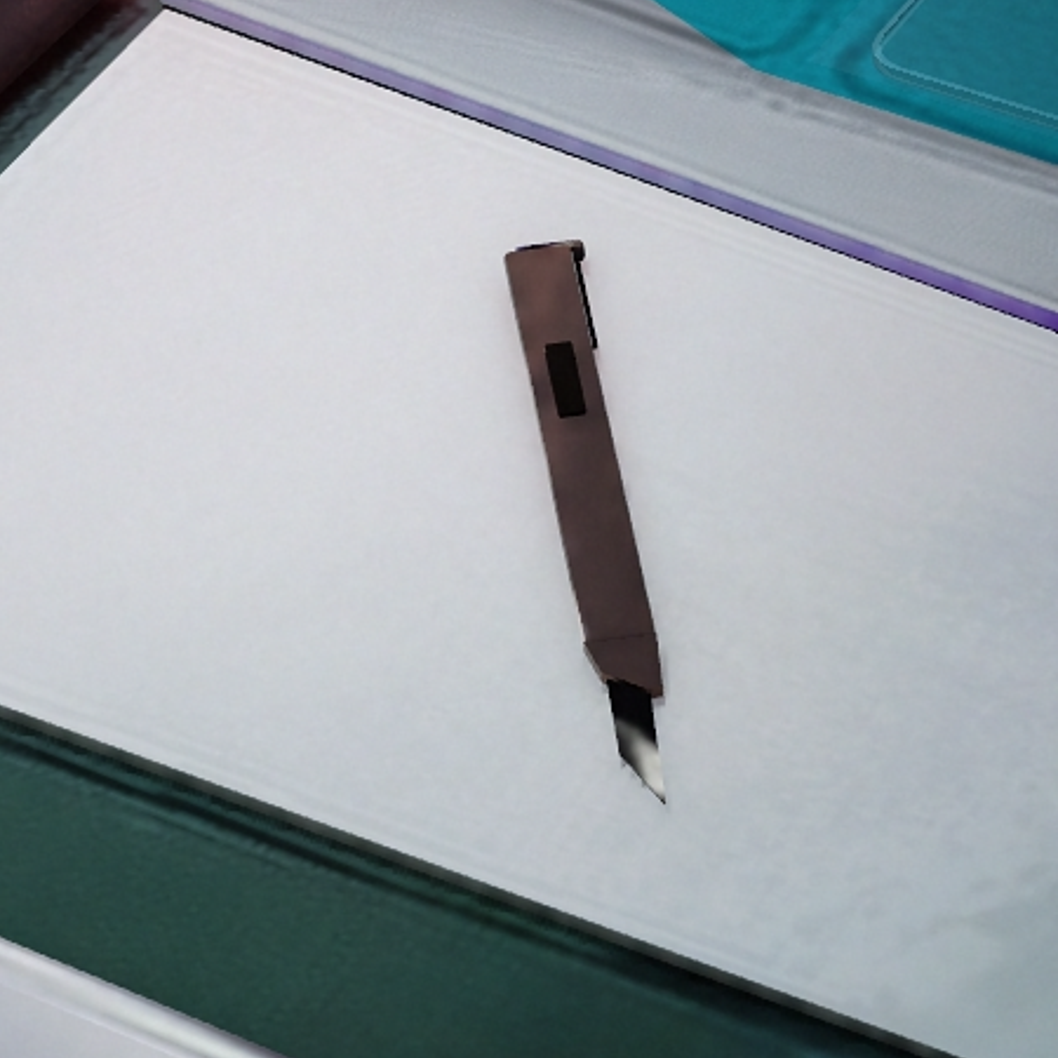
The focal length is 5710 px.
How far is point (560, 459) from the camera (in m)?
1.145
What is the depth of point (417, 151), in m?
1.232
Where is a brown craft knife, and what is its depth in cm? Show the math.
Pixel: (596, 490)
Edge pixels: (560, 530), (629, 517)
Size in the image = sqrt((629 - 560)**2 + (530 - 517)**2) = 70 px
True size ~ 1.4 cm
Distance from the camera = focal length * true size / size in the image = 5710 * 1.4 / 70 = 114.2 cm
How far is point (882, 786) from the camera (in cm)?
107.7
